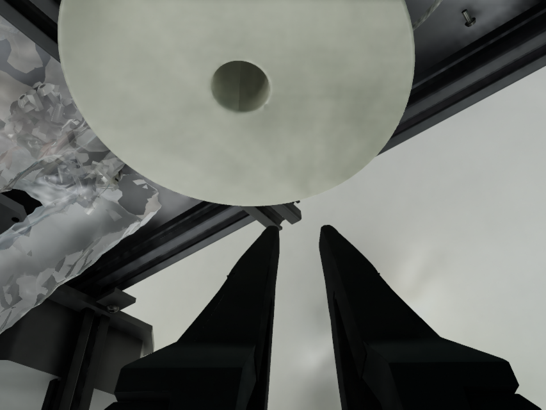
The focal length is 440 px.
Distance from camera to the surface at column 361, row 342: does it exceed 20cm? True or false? False
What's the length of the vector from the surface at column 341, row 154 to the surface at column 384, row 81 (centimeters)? 2.9cm or so.
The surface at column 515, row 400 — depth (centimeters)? Looks like 8.2cm.
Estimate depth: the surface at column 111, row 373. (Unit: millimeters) About 307mm.
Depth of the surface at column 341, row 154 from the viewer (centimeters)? Looks like 15.0cm.
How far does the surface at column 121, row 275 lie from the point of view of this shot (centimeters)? Approximately 31.1cm.
